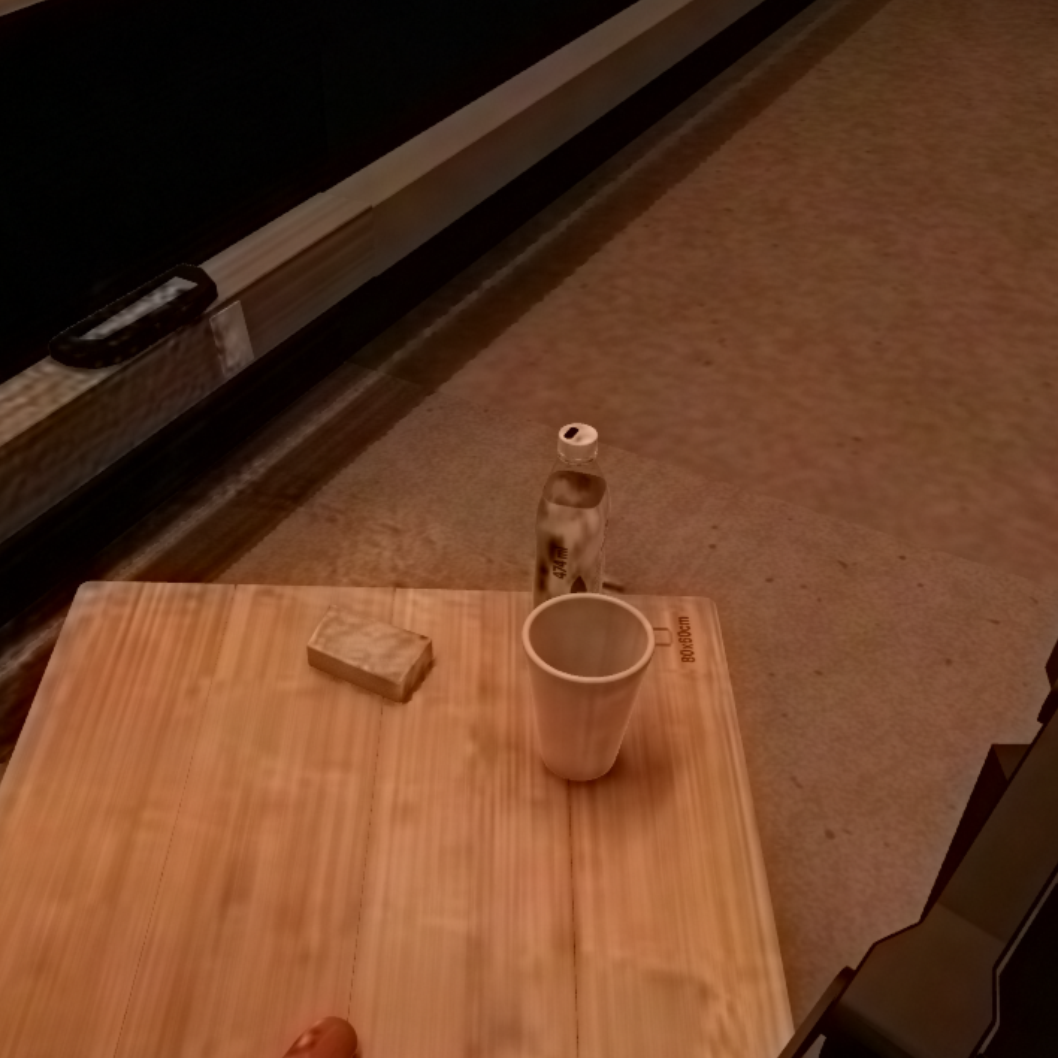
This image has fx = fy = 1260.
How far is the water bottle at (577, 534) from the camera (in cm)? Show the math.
Actual size ≈ 5.9 cm
Edge pixels: (535, 531), (606, 536)
Size in pixels = √((606 - 535)² + (536 - 531)²) = 71 px
Depth = focal length × actual size / size in pixels = 1260 × 5.9 / 71 = 104.7 cm
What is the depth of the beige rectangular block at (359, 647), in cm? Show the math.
Actual size ≈ 10.1 cm
Edge pixels: (316, 629), (421, 673)
Size in pixels = √((421 - 316)² + (673 - 629)²) = 114 px
Depth = focal length × actual size / size in pixels = 1260 × 10.1 / 114 = 111.6 cm
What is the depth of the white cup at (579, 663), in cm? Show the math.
Actual size ≈ 14.4 cm
Edge pixels: (544, 763), (604, 595)
Size in pixels = √((604 - 544)² + (763 - 595)²) = 178 px
Depth = focal length × actual size / size in pixels = 1260 × 14.4 / 178 = 101.9 cm
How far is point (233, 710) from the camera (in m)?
1.06
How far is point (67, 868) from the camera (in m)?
0.94
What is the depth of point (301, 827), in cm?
96.6
